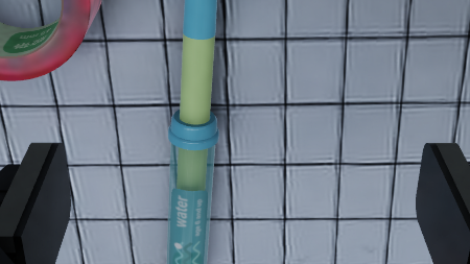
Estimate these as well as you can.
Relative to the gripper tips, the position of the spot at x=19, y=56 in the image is higher.
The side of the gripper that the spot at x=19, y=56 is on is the left.
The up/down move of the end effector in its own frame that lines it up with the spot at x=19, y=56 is 0.081 m down.
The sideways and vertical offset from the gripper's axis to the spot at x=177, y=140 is 0.039 m left and 0.147 m down.
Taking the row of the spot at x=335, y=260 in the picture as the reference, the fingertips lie above it.
